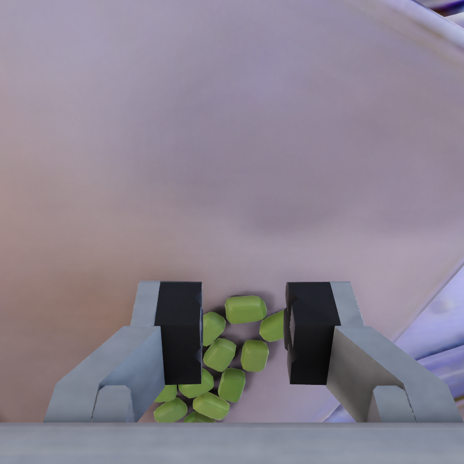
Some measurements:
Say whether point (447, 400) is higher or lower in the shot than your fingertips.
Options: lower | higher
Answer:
lower
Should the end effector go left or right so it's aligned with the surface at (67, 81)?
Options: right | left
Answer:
left
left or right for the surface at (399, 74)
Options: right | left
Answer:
right
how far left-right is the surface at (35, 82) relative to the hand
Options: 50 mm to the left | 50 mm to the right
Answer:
50 mm to the left
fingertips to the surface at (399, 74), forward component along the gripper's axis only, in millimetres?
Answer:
26 mm
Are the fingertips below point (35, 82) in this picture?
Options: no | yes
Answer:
yes
